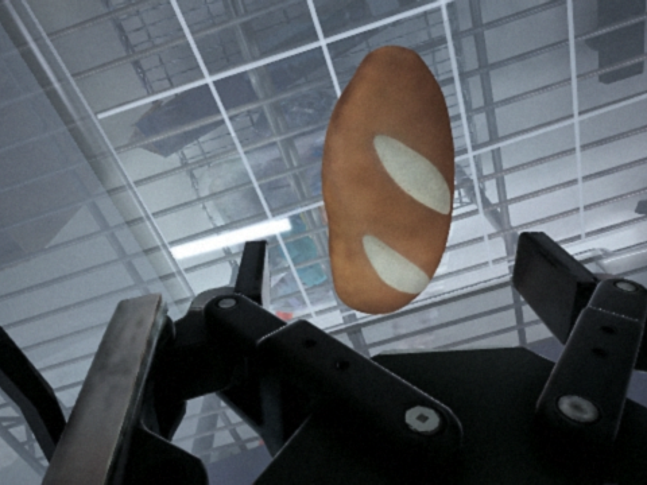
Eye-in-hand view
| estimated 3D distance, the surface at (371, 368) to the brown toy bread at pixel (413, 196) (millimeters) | 134 |
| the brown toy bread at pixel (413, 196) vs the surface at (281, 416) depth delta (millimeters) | 110 |
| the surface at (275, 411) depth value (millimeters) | 100 |
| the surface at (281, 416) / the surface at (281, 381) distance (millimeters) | 10 |
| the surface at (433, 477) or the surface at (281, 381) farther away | surface at (281, 381) |
